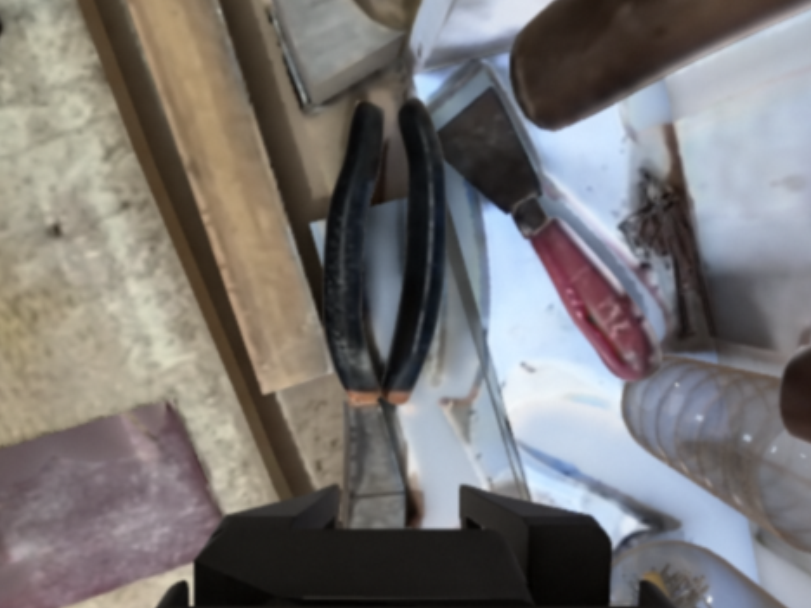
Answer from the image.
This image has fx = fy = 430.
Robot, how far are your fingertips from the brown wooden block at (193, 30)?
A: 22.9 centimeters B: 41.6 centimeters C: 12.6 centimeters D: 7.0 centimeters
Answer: A
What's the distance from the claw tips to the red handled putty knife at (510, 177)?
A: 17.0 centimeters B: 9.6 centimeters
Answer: A
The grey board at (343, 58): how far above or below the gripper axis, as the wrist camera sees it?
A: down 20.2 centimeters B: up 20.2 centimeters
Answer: B
